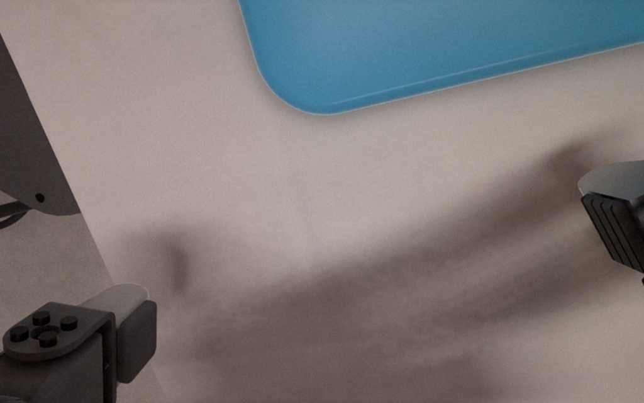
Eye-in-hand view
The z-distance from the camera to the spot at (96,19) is 16.6 centimeters.
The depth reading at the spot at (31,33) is 17.0 centimeters.
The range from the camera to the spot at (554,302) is 18.3 centimeters.
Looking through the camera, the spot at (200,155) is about 17.9 centimeters away.
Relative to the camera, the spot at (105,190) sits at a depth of 18.9 centimeters.
